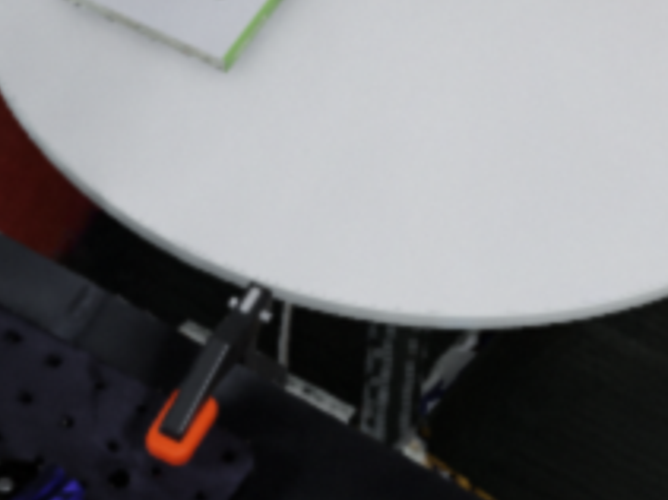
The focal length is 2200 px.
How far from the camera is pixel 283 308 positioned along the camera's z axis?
6.853 ft

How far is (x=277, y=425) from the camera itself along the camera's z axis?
1095 mm

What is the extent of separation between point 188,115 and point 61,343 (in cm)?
22.4

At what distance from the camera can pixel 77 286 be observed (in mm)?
1138

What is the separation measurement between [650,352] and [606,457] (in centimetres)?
12.3

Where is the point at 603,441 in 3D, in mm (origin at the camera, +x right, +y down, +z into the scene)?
(245, 174, 2018)

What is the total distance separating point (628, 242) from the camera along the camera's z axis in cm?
124.0

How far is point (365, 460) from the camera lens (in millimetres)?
1085

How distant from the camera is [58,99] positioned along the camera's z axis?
1.284m

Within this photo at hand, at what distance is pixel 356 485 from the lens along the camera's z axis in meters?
1.077

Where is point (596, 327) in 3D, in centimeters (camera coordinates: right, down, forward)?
(24.8, 7.3, 208.9)

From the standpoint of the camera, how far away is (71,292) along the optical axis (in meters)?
1.136

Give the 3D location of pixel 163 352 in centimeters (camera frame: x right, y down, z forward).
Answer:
(-8.7, 5.2, 111.7)

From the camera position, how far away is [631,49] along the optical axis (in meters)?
1.321
